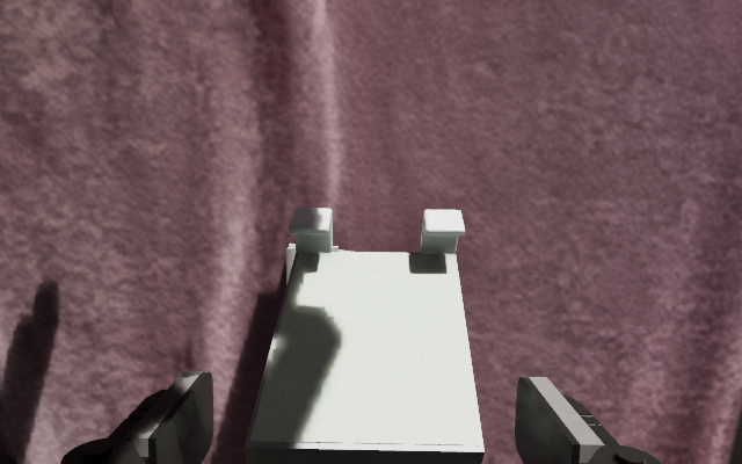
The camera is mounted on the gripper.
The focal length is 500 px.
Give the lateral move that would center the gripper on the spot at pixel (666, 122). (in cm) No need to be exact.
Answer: 12 centimetres to the right, roughly.
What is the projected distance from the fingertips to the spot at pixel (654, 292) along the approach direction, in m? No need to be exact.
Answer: Close to 0.07 metres.
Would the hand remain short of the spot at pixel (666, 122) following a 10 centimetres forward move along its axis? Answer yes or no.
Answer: no
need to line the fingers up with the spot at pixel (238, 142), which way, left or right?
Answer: My answer: left.
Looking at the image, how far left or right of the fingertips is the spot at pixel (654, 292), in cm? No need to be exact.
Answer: 12 centimetres to the right, roughly.
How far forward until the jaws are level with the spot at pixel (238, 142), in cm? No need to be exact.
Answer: About 7 centimetres along the axis.
